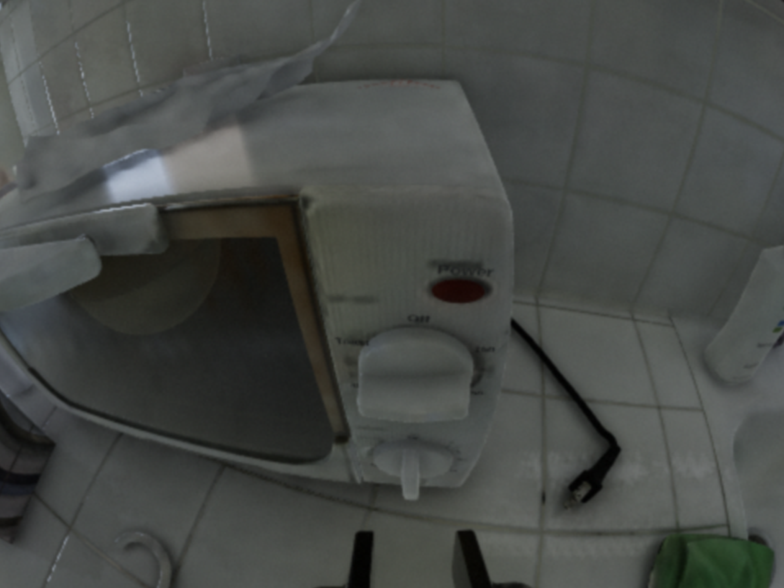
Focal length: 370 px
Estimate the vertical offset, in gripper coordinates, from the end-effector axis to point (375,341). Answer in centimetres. Up 7.5 cm
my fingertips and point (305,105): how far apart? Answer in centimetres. Roughly 21.6 cm
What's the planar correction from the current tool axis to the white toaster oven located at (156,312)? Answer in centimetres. Left 10.1 cm, up 8.4 cm
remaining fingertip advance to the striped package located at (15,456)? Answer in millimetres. Roughly 57 mm
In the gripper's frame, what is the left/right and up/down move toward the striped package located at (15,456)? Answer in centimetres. Left 32.6 cm, down 4.0 cm
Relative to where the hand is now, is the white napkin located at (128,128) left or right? Left
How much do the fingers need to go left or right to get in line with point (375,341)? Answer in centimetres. Left 1.3 cm
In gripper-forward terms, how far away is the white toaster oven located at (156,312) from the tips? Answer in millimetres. Roughly 15 mm
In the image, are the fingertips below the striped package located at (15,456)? Yes
